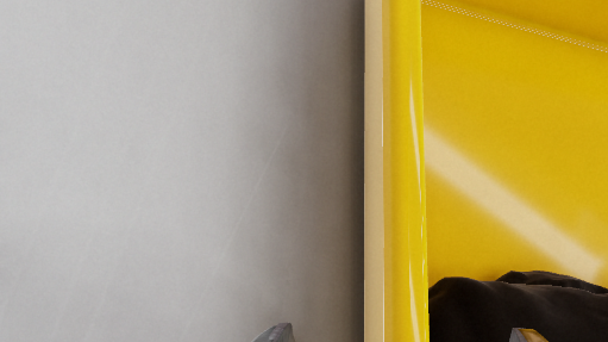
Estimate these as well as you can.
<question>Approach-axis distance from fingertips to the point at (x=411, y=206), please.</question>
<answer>The approach depth from the fingertips to the point at (x=411, y=206) is about 2.3 in.</answer>
